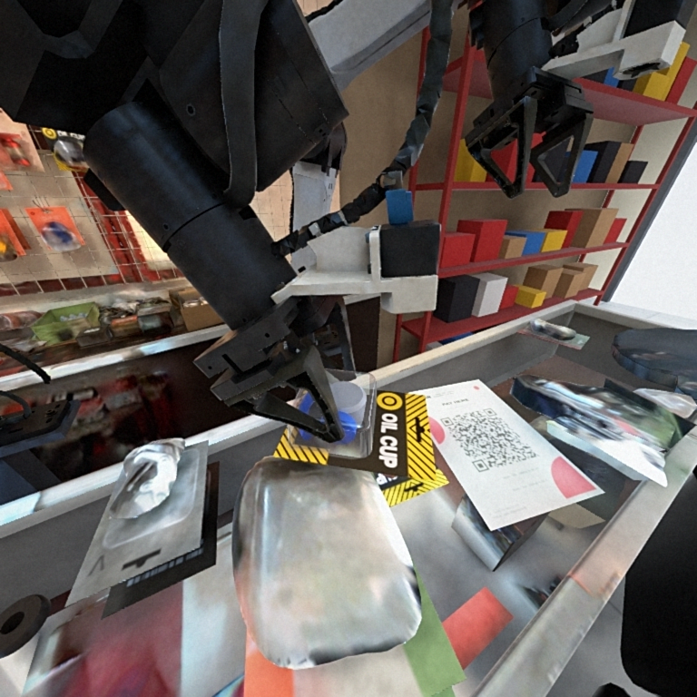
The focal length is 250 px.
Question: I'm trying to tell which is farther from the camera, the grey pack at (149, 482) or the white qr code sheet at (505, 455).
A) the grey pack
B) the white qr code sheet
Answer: B

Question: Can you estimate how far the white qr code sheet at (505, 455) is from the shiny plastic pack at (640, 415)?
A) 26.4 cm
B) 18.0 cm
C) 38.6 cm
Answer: B

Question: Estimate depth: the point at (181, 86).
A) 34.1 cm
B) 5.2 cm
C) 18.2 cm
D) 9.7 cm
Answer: D

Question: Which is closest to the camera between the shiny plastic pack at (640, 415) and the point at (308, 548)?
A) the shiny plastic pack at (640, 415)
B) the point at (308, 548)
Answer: B

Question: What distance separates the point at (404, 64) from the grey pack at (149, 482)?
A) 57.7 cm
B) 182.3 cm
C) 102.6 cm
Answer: B

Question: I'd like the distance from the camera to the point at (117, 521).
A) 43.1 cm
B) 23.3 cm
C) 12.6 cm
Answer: B

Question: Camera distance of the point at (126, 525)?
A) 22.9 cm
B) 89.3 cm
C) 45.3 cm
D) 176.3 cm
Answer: A

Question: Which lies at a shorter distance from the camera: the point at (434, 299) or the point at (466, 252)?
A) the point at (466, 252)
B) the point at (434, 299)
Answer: B

